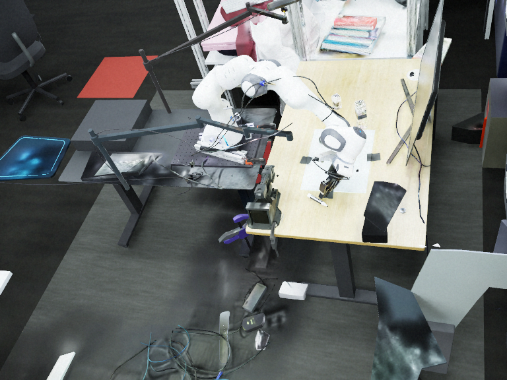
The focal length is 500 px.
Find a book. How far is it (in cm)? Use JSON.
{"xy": [349, 40], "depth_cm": 294.2}
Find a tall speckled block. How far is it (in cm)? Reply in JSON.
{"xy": [363, 119], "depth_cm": 242.7}
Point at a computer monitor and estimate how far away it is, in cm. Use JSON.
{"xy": [430, 70], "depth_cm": 207.0}
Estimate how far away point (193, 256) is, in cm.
314.6
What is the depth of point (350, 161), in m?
2.08
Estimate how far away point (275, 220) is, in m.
2.23
